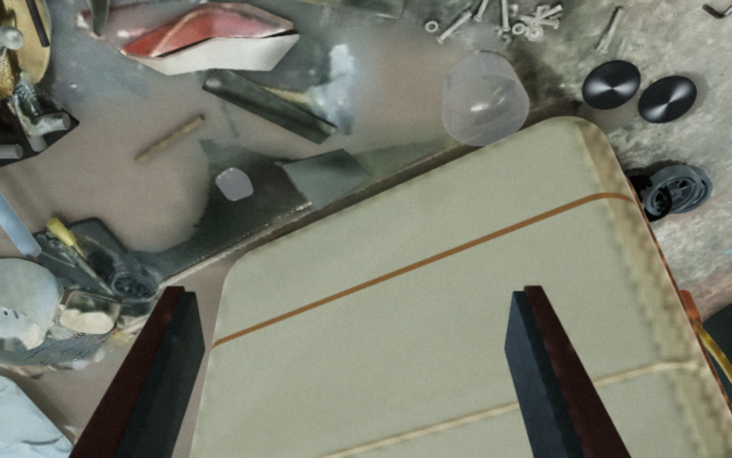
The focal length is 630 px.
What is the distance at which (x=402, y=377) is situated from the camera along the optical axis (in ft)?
1.444

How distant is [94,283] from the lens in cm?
69.2

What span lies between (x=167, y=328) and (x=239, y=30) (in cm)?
38.1

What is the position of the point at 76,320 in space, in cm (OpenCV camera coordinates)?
(-32.2, 10.1, 70.3)

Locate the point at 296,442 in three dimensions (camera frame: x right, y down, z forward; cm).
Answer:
(-5.0, 15.3, 45.5)

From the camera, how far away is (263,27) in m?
0.477

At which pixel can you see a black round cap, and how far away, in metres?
(606, 82), 0.516 metres

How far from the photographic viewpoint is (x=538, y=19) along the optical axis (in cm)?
47.7

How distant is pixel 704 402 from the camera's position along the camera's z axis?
33.5 centimetres

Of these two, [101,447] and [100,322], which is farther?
[100,322]

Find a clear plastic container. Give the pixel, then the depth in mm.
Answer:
(467,112), 540 mm

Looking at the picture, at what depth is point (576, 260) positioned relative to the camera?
42.3 centimetres

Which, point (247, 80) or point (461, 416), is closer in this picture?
point (461, 416)

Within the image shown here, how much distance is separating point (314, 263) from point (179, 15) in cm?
23.4

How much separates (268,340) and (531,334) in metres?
0.423

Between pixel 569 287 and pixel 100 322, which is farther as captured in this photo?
pixel 100 322

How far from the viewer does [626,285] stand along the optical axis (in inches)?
15.45

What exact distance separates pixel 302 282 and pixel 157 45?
229 millimetres

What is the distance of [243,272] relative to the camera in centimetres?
62.2
